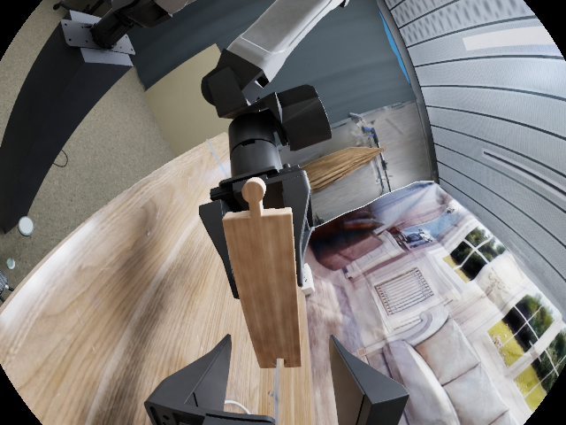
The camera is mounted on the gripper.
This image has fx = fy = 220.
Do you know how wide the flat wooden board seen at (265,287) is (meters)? Around 0.039 m across.
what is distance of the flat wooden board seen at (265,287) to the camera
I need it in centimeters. 13.4 cm.
